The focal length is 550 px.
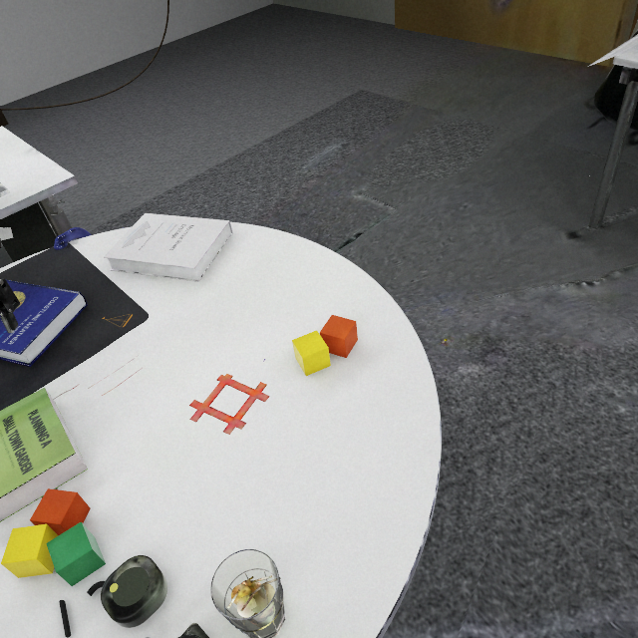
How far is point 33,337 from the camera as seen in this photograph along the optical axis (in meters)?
1.066

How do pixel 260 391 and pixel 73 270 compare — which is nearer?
pixel 260 391

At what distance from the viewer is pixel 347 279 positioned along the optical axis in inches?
45.43

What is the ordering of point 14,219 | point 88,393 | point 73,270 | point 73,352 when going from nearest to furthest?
point 88,393, point 73,352, point 73,270, point 14,219

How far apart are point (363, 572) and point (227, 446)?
294mm

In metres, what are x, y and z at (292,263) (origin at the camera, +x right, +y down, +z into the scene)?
(-0.058, -0.122, 1.214)

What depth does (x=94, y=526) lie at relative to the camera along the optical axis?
0.811 m

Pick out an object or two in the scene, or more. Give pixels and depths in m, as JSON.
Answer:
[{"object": "yellow cube", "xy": [316, 359], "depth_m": 0.958}, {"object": "green cube", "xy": [74, 547], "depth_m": 0.738}, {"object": "clear glass", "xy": [238, 580], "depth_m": 0.665}, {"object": "white book", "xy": [181, 259], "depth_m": 1.203}]

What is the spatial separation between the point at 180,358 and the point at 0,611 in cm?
47.1

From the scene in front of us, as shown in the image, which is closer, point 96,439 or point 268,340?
point 96,439

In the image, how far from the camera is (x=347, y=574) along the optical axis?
722mm

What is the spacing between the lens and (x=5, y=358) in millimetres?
1086

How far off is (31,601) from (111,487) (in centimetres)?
17.7

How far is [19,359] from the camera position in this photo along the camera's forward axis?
1.071 m

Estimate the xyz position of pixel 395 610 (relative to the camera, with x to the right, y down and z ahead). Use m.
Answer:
(0.096, 0.369, 0.693)

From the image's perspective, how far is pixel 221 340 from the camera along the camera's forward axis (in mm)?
1064

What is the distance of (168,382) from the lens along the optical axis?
1.001 meters

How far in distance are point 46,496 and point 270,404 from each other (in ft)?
1.189
